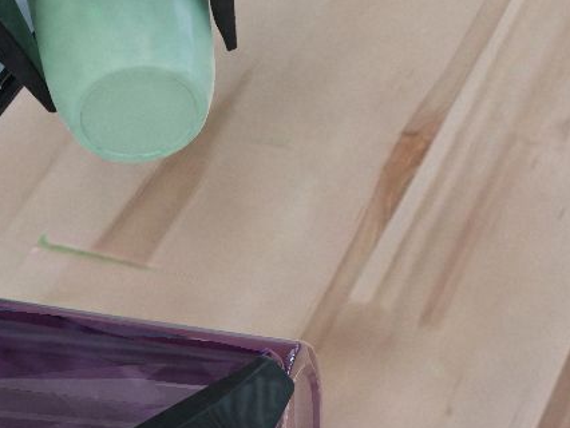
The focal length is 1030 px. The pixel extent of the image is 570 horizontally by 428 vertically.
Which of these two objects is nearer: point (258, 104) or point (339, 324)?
point (339, 324)

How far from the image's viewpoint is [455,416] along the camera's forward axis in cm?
36.5

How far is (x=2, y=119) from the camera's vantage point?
0.530 metres

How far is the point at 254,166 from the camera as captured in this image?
46.0 centimetres

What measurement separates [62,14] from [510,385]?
0.701ft

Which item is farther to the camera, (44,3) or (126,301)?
(126,301)

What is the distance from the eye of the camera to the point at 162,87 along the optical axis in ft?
1.239

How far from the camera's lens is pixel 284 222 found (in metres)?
0.437

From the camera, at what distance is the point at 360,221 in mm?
425

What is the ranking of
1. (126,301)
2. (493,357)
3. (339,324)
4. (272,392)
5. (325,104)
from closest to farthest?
(272,392), (493,357), (339,324), (126,301), (325,104)

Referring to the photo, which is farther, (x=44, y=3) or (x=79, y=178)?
(x=79, y=178)

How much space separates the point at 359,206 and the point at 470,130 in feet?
0.190

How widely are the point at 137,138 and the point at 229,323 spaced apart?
8.4cm

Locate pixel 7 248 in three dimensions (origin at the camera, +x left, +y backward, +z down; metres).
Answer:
(0.129, -0.477, 0.016)

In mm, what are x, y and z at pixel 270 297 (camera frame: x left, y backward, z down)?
(6, -417, 34)

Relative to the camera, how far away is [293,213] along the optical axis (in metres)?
0.438

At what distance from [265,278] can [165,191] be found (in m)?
0.074

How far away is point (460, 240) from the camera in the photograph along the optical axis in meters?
0.405

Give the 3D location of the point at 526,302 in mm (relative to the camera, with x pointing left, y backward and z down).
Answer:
(-90, -381, 33)

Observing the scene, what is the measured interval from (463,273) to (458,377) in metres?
0.044

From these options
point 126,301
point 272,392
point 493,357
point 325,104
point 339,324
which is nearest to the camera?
point 272,392

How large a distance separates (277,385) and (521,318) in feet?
0.571

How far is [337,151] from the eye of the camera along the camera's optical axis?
1.476 ft
